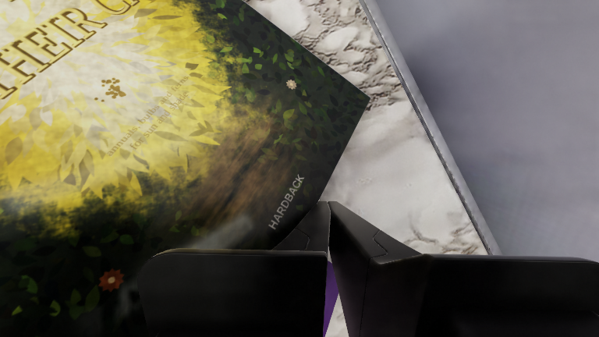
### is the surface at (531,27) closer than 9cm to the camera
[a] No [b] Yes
a

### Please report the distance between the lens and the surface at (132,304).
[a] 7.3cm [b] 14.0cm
a

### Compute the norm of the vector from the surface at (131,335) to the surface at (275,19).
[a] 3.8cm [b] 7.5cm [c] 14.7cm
c

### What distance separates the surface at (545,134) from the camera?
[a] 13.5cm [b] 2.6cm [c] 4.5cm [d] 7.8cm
a

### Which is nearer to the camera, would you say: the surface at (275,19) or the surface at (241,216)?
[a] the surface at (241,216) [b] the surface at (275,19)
a

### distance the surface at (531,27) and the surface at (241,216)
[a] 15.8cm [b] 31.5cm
a

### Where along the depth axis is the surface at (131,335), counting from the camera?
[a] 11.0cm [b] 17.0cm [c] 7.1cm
c

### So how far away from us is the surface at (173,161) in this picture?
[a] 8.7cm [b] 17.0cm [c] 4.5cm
a

